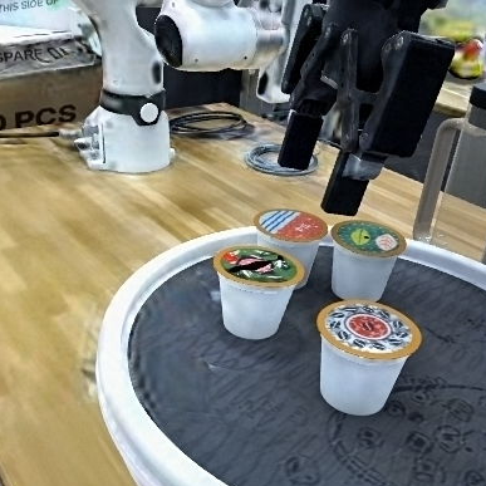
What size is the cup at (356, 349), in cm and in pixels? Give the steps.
Physical span ≈ 5.9 cm
Edge pixels: (326, 400), (384, 305)
Span in pixels = sqrt((384 - 326)^2 + (400 - 305)^2) = 111 px
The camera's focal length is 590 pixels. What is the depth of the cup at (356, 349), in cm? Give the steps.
Distance from the camera = focal length * physical span / span in pixels = 590 * 5.9 / 111 = 31.4 cm
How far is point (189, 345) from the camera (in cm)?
34.9
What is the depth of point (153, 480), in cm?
26.5
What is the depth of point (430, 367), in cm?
34.4
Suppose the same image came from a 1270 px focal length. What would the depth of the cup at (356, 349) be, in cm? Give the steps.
Distance from the camera = focal length * physical span / span in pixels = 1270 * 5.9 / 111 = 67.5 cm
